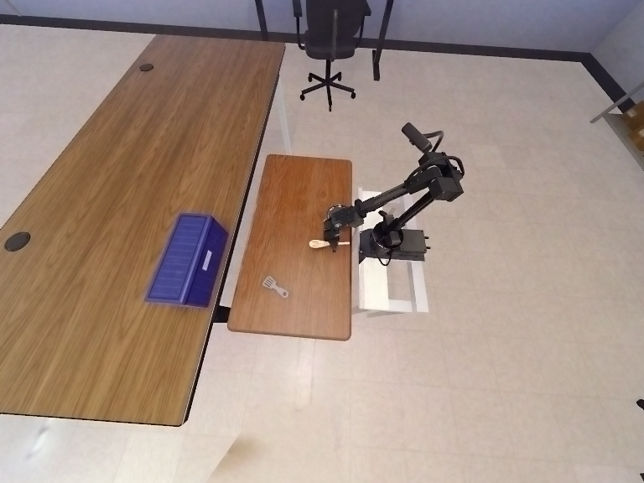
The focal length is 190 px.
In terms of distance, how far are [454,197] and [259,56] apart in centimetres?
127.7

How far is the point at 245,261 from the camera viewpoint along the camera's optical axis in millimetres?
698

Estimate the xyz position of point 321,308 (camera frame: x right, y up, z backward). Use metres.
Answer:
(-0.001, -0.221, -0.642)

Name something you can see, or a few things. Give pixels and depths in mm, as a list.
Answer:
- blue bin [181, 274]: 461 mm

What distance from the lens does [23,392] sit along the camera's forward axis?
46.1 centimetres

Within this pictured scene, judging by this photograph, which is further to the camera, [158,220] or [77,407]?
[158,220]

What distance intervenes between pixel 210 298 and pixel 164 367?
0.184 meters

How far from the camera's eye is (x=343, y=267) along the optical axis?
697mm

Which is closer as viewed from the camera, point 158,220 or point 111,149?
point 158,220

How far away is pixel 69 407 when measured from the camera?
45.1 centimetres

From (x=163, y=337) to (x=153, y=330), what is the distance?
3.5 cm

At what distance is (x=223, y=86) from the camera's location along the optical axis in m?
0.937

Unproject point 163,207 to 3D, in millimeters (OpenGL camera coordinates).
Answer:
(-547, 117, -667)

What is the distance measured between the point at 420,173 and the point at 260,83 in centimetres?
98.4

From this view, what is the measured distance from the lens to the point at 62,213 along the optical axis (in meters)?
0.649

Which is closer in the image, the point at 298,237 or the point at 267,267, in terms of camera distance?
the point at 267,267

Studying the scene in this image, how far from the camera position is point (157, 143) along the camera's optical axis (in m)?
0.781

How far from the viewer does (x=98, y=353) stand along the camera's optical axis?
1.624 ft
